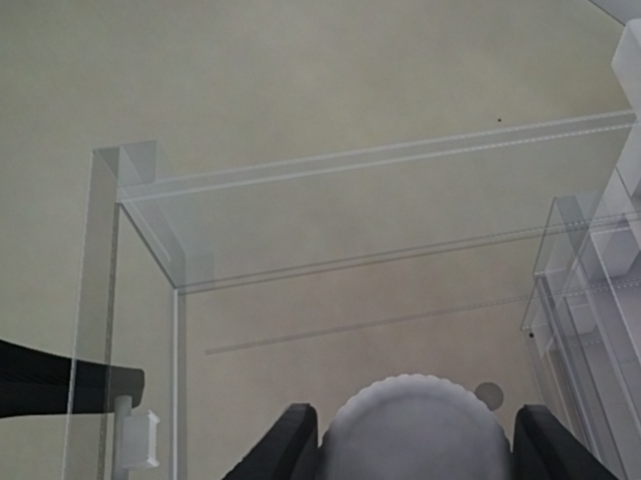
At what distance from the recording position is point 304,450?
0.106 m

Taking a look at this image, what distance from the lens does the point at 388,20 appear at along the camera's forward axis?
0.547 m

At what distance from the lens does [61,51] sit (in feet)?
1.859

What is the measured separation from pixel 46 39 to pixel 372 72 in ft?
0.909

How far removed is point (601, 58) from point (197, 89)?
32.1cm

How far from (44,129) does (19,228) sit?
0.089 m

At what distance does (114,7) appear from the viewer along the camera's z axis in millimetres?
590

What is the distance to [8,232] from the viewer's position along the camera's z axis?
0.475 m

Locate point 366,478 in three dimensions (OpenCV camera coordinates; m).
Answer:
(0.008, 0.042, 0.115)

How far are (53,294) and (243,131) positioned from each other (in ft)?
0.562

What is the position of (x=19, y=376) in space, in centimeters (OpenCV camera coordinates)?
(-8.2, 3.8, 19.2)

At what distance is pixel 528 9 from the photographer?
53.7cm

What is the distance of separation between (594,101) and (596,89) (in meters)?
0.013

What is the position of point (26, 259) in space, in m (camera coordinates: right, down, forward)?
(-0.193, 0.013, 0.461)

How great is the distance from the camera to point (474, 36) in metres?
0.527

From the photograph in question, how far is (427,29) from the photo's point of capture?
0.537 meters

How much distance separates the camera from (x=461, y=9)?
1.789 ft
